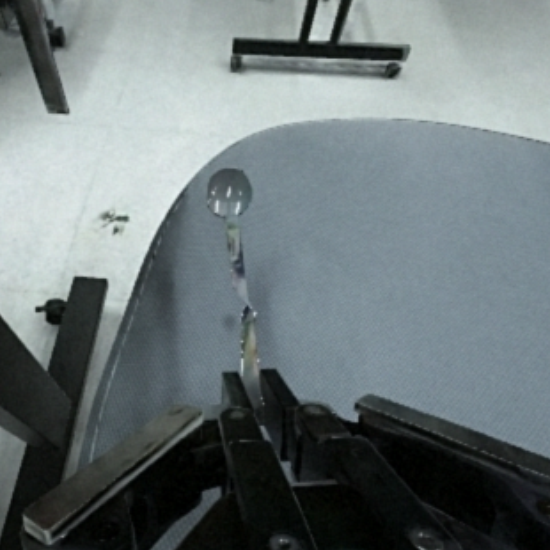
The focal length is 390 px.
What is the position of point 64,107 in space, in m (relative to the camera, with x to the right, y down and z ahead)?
(-0.160, -0.123, 0.282)

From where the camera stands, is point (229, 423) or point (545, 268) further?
point (545, 268)

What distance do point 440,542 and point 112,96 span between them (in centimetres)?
149.0

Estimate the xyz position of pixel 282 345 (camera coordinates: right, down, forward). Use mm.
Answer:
(1, 43, 229)

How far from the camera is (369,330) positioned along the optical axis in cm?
25.0

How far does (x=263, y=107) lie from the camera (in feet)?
4.524

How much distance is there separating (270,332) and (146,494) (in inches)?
5.85

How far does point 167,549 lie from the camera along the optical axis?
15.2 cm

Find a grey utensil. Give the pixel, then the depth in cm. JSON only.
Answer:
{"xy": [227, 196], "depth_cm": 22.5}

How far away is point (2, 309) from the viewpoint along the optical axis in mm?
760

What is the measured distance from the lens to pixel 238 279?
0.193m

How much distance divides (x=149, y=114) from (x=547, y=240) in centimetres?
121.1

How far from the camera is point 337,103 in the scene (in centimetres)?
145.1

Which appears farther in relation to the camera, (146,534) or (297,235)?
(297,235)

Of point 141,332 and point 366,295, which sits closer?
point 141,332

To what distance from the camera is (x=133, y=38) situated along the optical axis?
4.999ft

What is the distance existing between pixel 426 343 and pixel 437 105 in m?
1.445

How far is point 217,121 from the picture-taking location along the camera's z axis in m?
1.298
